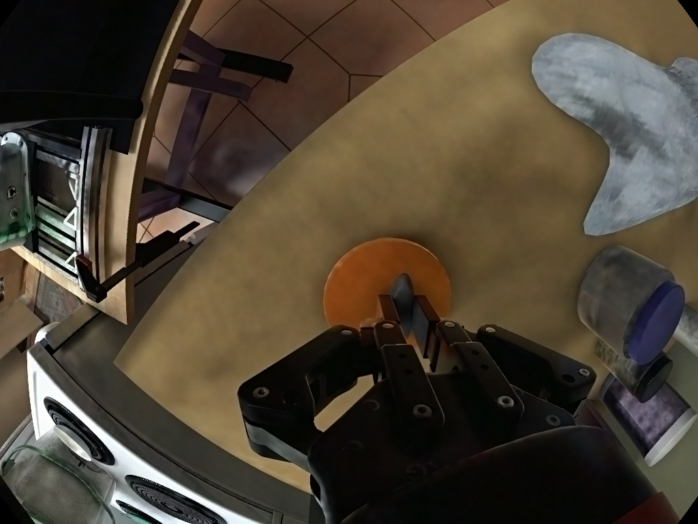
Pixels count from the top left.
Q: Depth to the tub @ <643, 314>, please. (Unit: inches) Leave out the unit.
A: 5.0
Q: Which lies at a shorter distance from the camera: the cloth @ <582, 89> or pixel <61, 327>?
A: cloth @ <582, 89>
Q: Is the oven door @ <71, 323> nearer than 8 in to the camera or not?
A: No.
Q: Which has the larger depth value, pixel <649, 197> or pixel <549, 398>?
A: pixel <649, 197>
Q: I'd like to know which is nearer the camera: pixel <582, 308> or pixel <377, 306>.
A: pixel <377, 306>
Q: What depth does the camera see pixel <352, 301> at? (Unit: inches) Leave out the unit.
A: 6.7
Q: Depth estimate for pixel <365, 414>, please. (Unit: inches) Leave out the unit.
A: 2.9
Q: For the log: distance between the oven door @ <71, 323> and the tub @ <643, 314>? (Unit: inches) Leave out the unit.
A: 29.6
